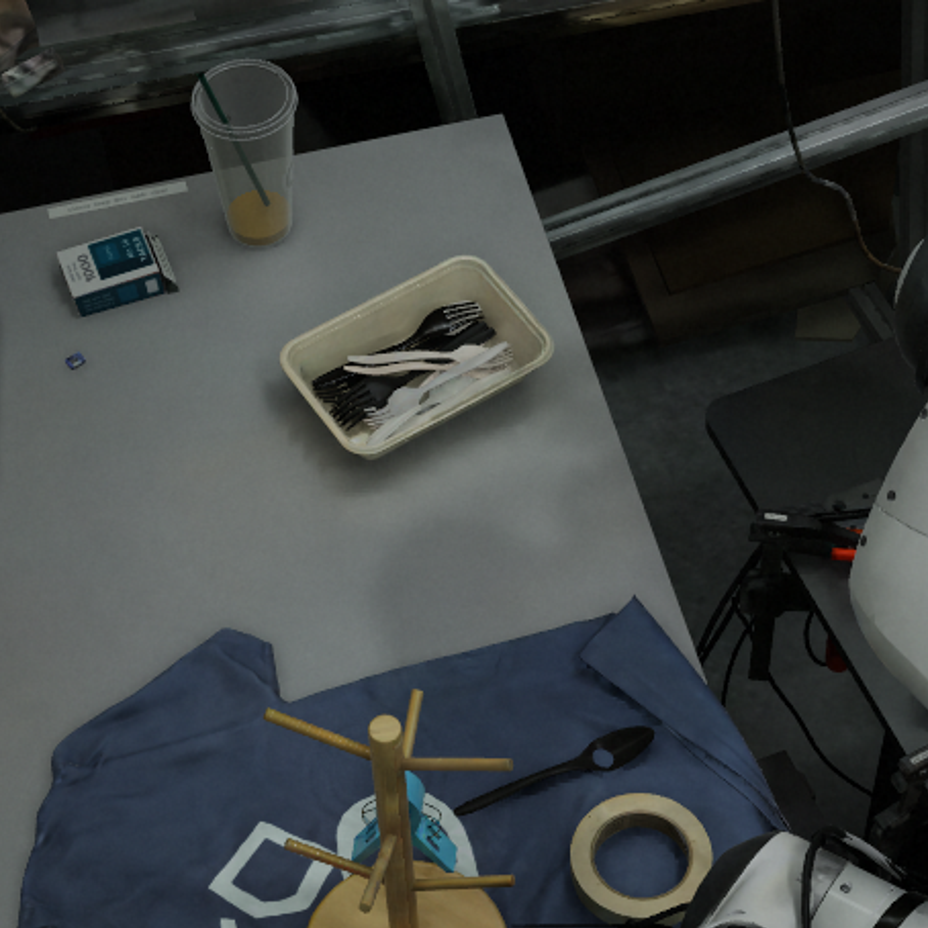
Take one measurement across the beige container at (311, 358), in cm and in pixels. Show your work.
Real size: about 21.6 cm
Opposite edges: (315, 409), (520, 300)
Apparent size = sqrt((520 - 315)^2 + (409 - 300)^2) = 232 px
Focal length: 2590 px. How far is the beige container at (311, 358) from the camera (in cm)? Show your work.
Distance from the camera = focal length * real size / apparent size = 2590 * 21.6 / 232 = 241.1 cm
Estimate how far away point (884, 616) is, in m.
1.50
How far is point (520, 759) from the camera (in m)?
2.14
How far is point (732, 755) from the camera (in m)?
2.12
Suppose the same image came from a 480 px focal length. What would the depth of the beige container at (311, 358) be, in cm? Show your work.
Distance from the camera = focal length * real size / apparent size = 480 * 21.6 / 232 = 44.7 cm
